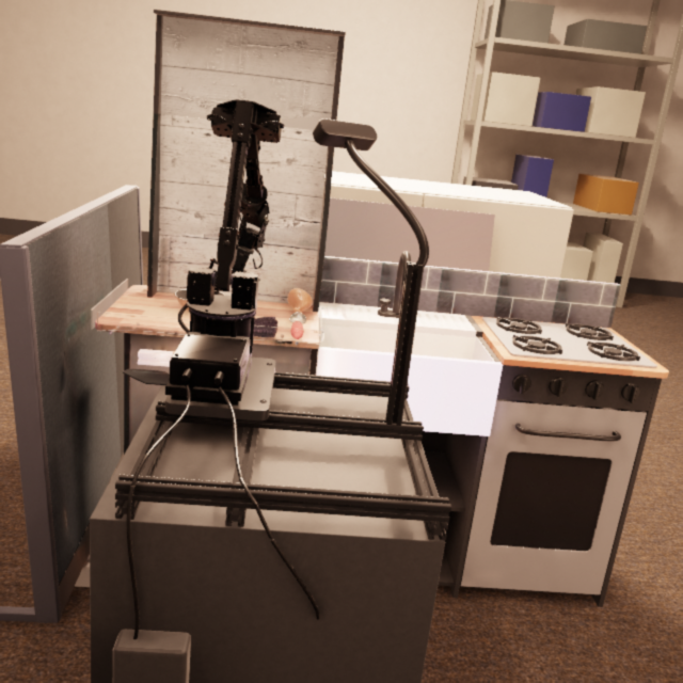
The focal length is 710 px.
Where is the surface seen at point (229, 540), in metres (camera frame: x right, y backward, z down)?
(-0.120, -0.762, 0.214)

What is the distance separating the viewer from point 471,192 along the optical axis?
2232mm

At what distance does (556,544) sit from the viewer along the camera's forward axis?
1423 mm

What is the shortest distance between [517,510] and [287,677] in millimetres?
706

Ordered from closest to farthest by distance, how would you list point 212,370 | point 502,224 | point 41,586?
1. point 212,370
2. point 41,586
3. point 502,224

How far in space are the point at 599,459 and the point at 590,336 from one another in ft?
0.810

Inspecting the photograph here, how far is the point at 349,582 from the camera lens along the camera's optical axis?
0.784 meters

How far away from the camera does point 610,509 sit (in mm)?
1399

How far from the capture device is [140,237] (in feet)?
6.161

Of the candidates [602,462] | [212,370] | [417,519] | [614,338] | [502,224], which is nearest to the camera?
[417,519]

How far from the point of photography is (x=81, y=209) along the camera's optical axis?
4.631 ft

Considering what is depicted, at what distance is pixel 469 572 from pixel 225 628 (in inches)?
29.84

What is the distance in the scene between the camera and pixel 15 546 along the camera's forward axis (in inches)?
57.53

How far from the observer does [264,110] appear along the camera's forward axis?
3.448 feet

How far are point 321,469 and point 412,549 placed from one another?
17.6 centimetres

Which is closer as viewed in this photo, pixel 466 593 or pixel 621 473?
pixel 621 473

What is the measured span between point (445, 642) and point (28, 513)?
783 millimetres

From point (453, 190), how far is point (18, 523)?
60.46 inches

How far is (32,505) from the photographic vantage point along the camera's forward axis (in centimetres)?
119.0

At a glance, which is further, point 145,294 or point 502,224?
point 502,224

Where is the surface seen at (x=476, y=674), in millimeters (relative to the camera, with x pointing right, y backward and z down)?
(239, -1253, 590)

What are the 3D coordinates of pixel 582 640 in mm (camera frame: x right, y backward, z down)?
(464, -1367, 578)
